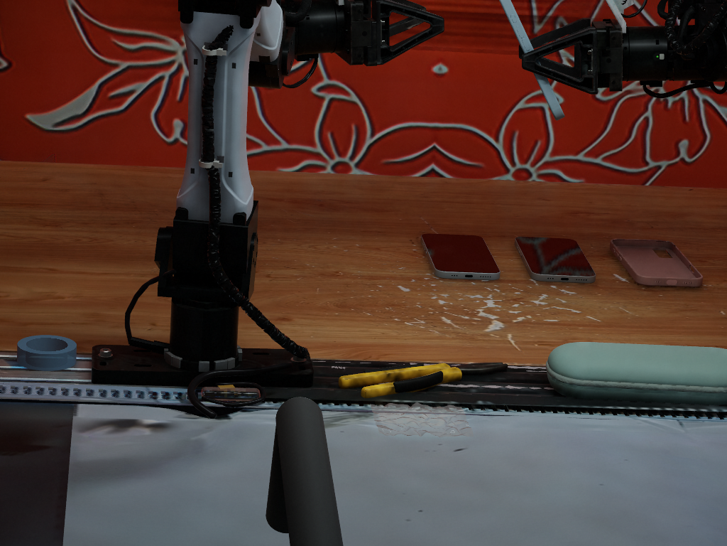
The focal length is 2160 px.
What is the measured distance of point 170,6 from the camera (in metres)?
2.682

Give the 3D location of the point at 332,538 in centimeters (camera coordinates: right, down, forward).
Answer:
(-1.5, 12.9, 105.0)

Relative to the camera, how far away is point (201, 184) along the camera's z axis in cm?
191.6

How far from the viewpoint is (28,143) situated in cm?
271.0

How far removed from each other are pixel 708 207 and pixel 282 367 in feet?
2.925

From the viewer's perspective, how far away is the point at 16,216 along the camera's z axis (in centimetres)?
243.9

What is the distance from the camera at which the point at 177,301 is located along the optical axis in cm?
195.4

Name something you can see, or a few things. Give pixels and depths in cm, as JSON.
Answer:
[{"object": "pink phone case", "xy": [646, 267], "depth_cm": 240.4}, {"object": "mint green zip case", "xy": [593, 362], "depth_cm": 196.6}, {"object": "yellow pliers", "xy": [409, 374], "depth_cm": 199.6}]

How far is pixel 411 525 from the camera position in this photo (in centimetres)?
168.3

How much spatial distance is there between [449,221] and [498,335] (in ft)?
1.371

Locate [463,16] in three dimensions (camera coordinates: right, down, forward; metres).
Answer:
(0.126, -0.323, 2.724)

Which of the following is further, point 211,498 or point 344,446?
point 344,446

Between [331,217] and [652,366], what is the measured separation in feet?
2.126

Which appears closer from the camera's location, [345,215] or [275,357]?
[275,357]

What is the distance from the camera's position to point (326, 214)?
8.321 ft

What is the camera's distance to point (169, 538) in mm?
1628

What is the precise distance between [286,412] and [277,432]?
0.012m

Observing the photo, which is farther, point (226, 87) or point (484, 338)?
point (484, 338)
